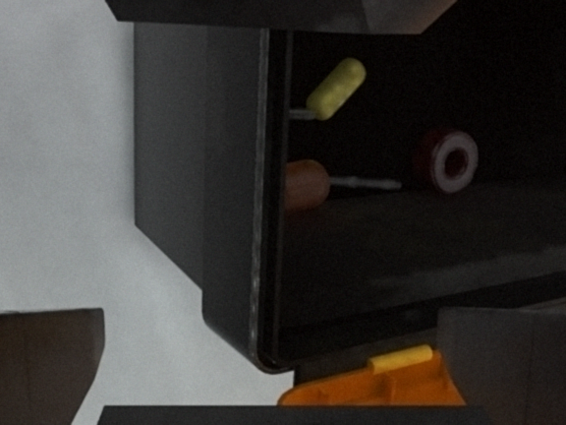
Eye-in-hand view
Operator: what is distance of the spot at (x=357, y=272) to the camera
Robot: roughly 13.0 inches
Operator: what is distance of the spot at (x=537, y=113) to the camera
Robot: roughly 20.2 inches
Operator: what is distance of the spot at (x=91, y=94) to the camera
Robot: roughly 13.7 inches
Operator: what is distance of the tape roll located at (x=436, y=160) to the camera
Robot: roughly 17.6 inches
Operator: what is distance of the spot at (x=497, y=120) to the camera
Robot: roughly 19.4 inches
